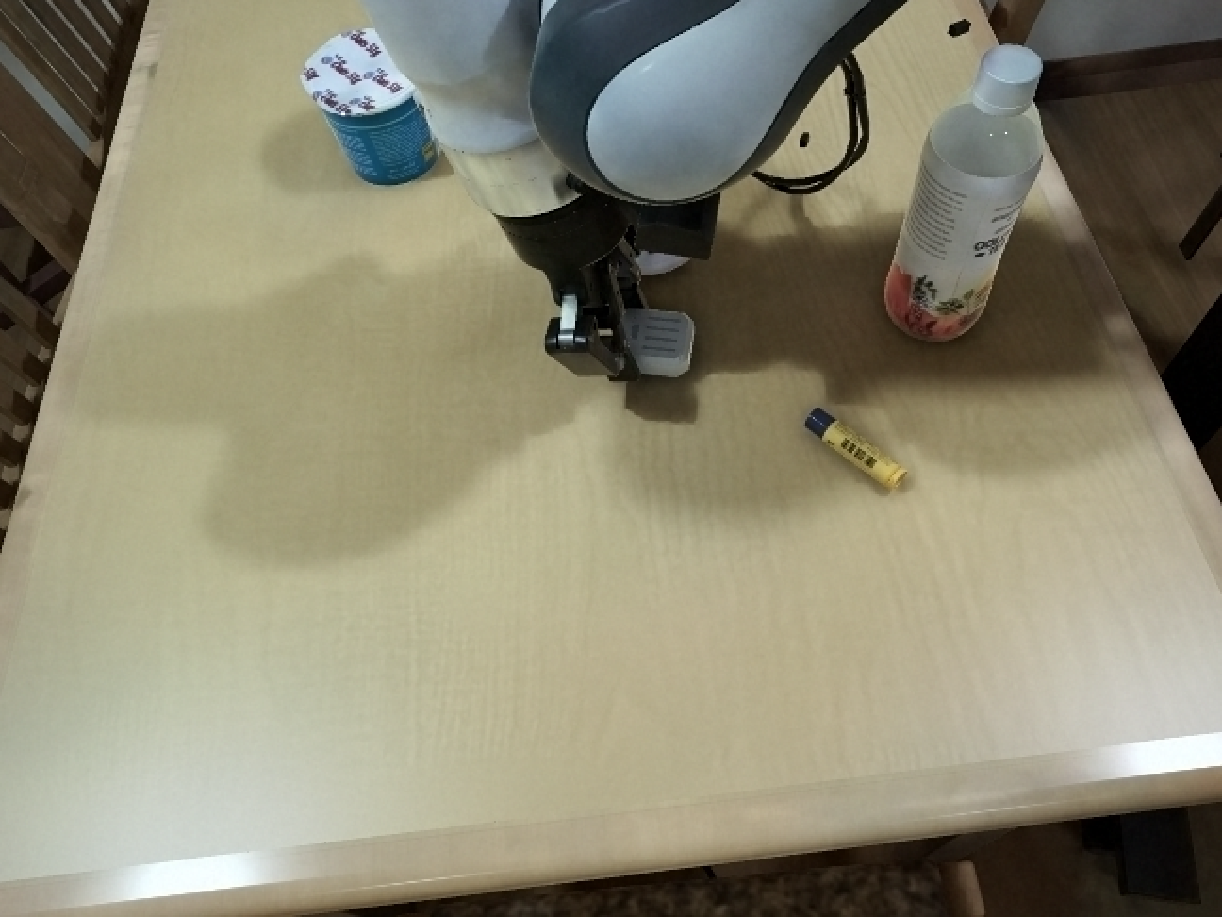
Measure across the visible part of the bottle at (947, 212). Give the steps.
Real size ≈ 6.1 cm
Opposite edges: (909, 202), (1010, 230)
Size in pixels = √((1010 - 909)² + (230 - 202)²) = 105 px
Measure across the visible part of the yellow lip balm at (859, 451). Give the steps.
Real size ≈ 5.4 cm
Opposite edges: (828, 429), (901, 481)
Size in pixels = √((901 - 828)² + (481 - 429)²) = 90 px
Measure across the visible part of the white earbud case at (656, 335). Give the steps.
Real size ≈ 4.4 cm
Opposite edges: (653, 375), (659, 311)
Size in pixels = √((659 - 653)² + (375 - 311)²) = 64 px
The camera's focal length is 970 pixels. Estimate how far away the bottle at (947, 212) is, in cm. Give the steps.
Distance = focal length · real size / size in pixels = 970 · 6.1 / 105 = 56.4 cm
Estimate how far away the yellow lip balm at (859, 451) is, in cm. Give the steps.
Distance = focal length · real size / size in pixels = 970 · 5.4 / 90 = 58.2 cm
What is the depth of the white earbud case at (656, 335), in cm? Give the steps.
Distance = focal length · real size / size in pixels = 970 · 4.4 / 64 = 66.7 cm
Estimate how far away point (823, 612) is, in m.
0.563
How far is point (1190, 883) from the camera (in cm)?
107.8
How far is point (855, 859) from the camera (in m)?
1.175
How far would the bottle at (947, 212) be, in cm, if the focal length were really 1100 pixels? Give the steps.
Distance = focal length · real size / size in pixels = 1100 · 6.1 / 105 = 63.9 cm
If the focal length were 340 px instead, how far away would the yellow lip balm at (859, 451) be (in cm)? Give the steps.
Distance = focal length · real size / size in pixels = 340 · 5.4 / 90 = 20.4 cm
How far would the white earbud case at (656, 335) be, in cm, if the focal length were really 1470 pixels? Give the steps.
Distance = focal length · real size / size in pixels = 1470 · 4.4 / 64 = 101.1 cm
